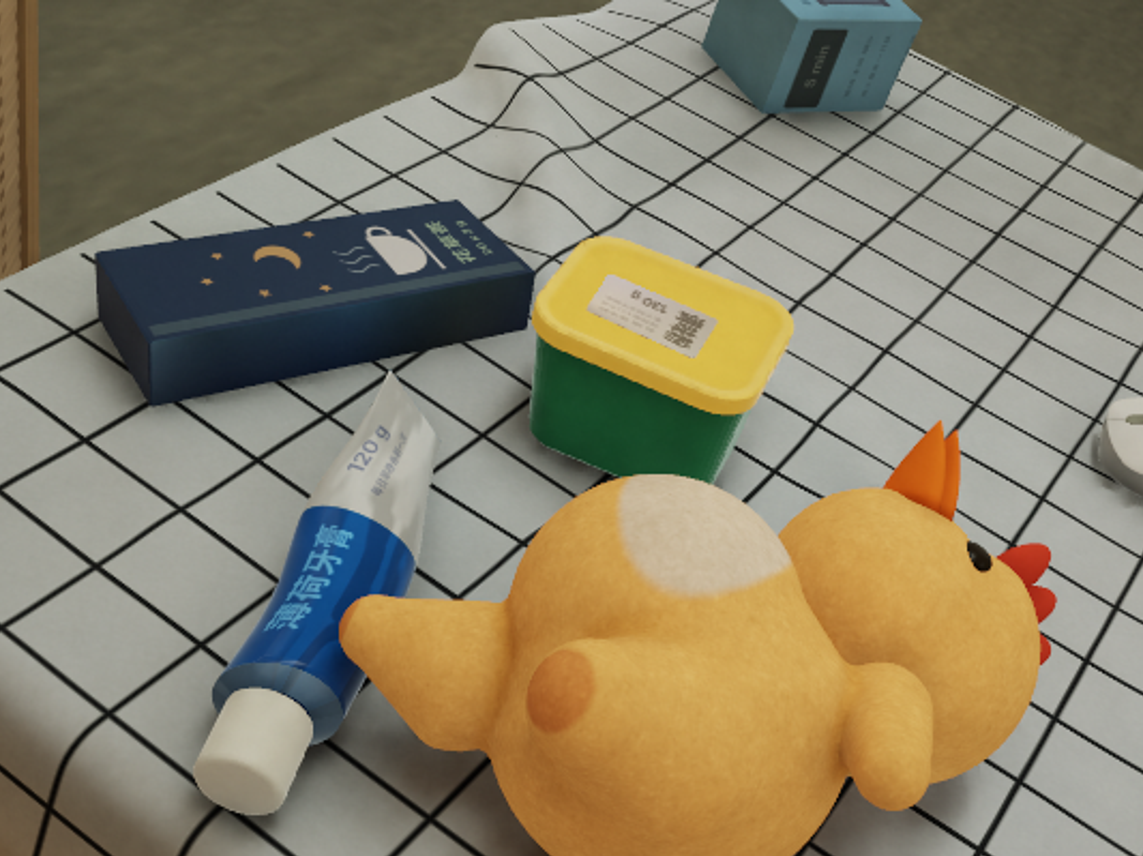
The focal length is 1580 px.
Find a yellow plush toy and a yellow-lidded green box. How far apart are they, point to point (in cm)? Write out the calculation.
Yellow plush toy: pixel (715, 719), depth ≈ 40.3 cm
Yellow-lidded green box: pixel (644, 430), depth ≈ 58.7 cm
Gap across the image ≈ 7.5 cm
Depth gap = 58.7 − 40.3 = 18.4 cm
Straight-line distance = √(gap across the image² + depth gap²) = √(7.5² + 18.4²) = 19.9 cm
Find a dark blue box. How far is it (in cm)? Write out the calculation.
Pixel: (322, 282)
Edges: (107, 331), (531, 269)
Apparent span = √((531 − 107)² + (331 − 269)²) = 429 px
Actual span ≈ 16.9 cm
Depth = focal length × actual span ÷ apparent span = 1580 × 16.9 ÷ 429 = 62.2 cm
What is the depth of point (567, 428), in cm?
60.1
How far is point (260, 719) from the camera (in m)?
0.450
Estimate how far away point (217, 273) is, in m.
0.598
